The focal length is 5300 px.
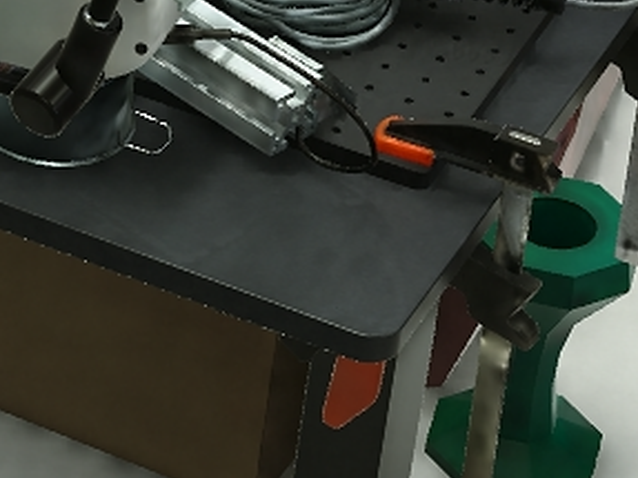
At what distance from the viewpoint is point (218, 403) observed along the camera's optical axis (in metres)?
3.860

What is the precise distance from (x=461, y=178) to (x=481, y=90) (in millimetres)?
75

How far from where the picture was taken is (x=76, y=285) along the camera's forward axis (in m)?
3.862

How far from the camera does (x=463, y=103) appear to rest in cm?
308.6

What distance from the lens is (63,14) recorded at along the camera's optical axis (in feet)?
9.618

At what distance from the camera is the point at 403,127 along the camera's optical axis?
9.948 feet

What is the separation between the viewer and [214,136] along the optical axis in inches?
120.14

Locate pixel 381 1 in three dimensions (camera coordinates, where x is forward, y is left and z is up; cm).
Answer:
(312.9, -3.7, 14.0)

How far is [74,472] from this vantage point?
3913 mm

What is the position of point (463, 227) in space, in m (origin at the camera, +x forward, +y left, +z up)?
(3.009, -0.082, 0.006)

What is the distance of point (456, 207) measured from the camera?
3024 mm

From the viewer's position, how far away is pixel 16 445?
12.895 ft

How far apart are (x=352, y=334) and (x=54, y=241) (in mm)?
183

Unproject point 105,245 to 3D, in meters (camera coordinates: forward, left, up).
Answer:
(2.959, 0.119, -0.004)
